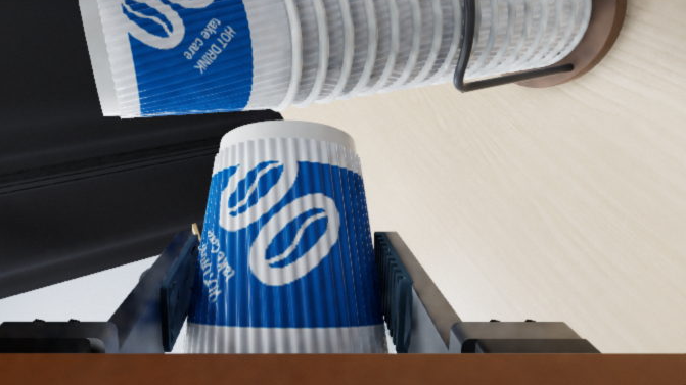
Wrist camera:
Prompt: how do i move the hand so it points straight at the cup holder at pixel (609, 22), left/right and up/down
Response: 21.1cm to the right, 10.6cm up

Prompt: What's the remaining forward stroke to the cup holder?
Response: About 12.7cm

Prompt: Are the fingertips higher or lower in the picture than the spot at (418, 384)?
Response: Higher

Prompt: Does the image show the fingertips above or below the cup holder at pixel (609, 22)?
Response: Below

